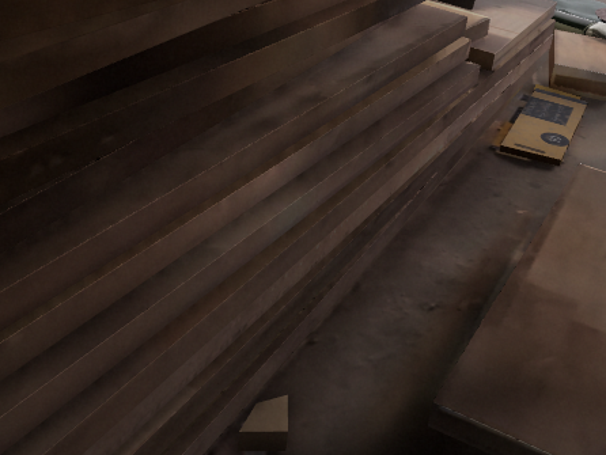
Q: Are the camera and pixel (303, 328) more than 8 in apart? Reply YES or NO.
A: YES
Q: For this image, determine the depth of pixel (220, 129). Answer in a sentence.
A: Its depth is about 16.4 in.
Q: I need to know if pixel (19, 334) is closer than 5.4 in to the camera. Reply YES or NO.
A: NO
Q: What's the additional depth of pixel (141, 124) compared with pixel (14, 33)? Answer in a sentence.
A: My estimate is 3.8 in.
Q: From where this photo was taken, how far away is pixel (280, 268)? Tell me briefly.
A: Roughly 16.9 in from the viewpoint.
